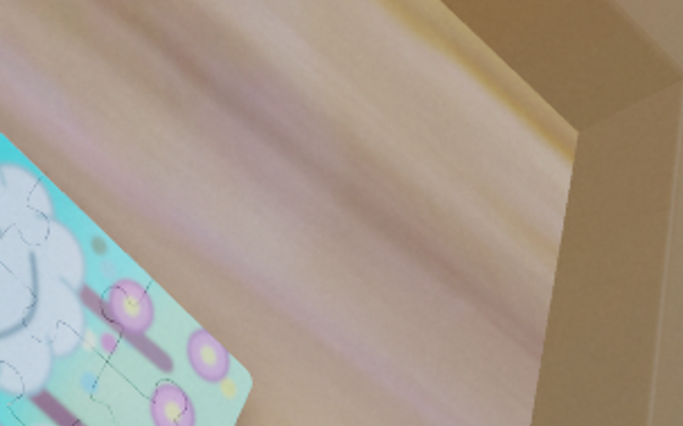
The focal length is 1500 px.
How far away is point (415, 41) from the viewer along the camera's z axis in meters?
0.263

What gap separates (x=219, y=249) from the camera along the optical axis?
21.2 cm

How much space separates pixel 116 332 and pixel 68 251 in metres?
0.012

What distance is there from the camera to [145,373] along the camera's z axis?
191 millimetres

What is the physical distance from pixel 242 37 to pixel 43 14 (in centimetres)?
3.7

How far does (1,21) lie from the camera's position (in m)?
0.200

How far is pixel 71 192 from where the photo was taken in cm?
19.7

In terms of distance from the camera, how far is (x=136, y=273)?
0.196m

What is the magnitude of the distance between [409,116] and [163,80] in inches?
2.07

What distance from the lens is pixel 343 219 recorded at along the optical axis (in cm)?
23.2

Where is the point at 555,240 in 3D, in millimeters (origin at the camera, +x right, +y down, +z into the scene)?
(38, 5, 269)

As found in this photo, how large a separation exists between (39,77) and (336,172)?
0.054 meters

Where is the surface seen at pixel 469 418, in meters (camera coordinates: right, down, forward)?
(0.020, 0.032, 0.235)

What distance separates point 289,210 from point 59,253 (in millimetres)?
46

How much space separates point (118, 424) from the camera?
0.607 ft

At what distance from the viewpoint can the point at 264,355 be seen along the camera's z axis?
8.28 inches

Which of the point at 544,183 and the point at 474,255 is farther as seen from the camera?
the point at 544,183

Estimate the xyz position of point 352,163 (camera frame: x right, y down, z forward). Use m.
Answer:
(0.002, -0.008, 0.239)
